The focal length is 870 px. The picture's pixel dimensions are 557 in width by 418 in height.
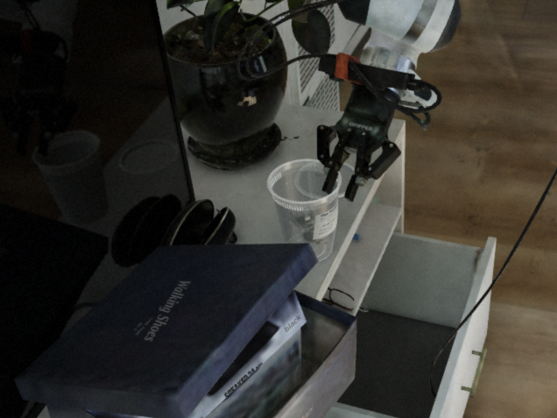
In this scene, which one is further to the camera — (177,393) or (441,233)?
(441,233)

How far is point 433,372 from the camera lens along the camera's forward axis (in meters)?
1.825

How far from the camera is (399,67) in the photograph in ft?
4.251

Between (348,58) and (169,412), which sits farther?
(348,58)

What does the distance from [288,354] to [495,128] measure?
6.036ft

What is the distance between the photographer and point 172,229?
4.488ft

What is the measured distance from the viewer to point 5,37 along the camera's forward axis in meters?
0.977

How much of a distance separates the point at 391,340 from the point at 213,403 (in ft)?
3.114

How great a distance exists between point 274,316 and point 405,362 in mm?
843

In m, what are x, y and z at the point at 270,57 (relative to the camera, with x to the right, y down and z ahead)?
(-0.014, -0.263, 1.503)

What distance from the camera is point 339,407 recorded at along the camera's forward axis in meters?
1.476

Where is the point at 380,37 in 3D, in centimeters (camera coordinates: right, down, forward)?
(15.5, -26.0, 131.0)

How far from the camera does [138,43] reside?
1246 mm

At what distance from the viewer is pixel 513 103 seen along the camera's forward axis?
9.469ft

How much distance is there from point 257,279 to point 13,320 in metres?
0.302

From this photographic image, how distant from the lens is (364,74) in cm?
123.5

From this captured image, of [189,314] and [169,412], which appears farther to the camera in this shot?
[189,314]
